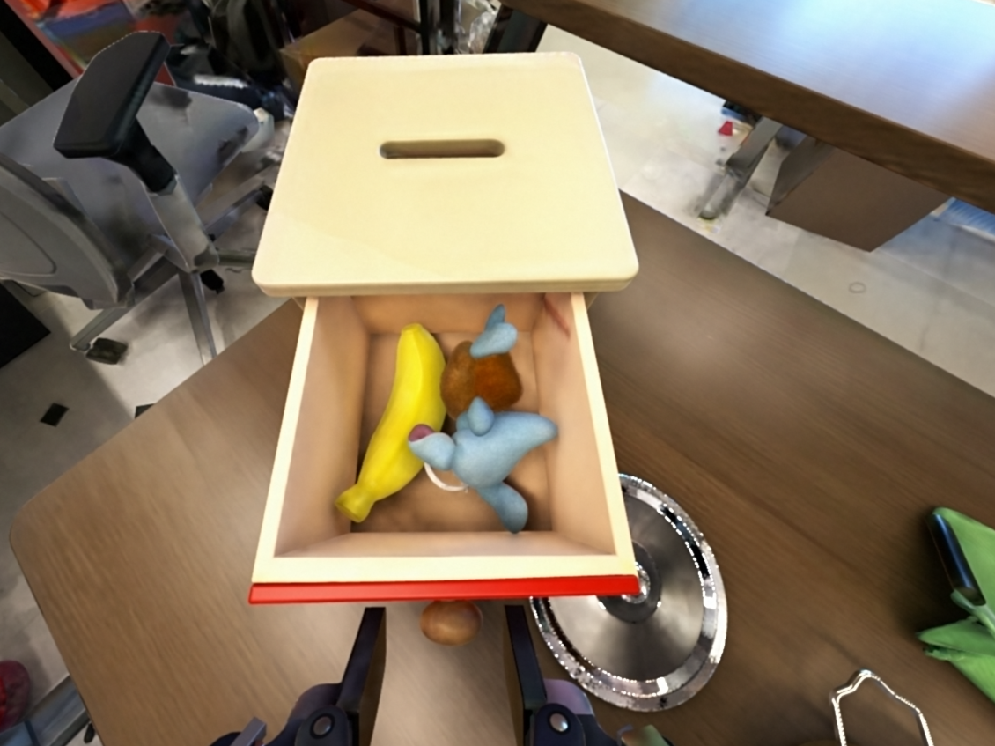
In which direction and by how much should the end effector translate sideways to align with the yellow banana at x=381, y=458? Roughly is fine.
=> Left: 3 cm
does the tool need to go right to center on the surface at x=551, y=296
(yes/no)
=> Yes
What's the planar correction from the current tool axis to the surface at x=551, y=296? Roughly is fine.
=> Right: 5 cm, then up: 13 cm
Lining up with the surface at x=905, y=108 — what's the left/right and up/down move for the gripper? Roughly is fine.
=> Right: 19 cm, then up: 20 cm
